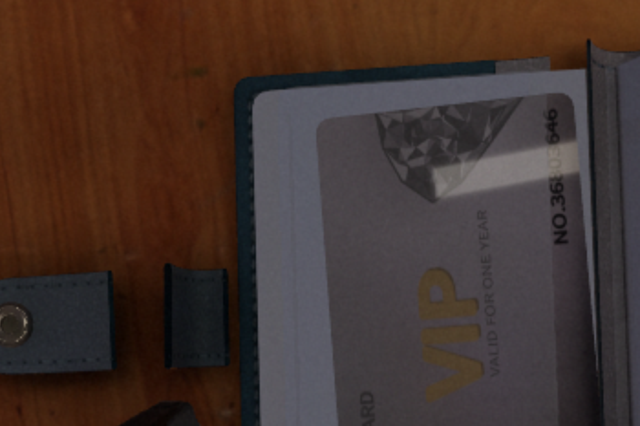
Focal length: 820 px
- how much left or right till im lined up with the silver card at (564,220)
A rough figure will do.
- right by 0.04 m
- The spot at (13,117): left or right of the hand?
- left
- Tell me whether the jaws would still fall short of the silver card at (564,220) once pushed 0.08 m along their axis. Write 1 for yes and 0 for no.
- 0
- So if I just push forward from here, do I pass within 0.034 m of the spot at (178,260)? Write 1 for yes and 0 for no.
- 0
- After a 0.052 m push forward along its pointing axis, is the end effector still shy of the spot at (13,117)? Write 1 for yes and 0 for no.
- 1
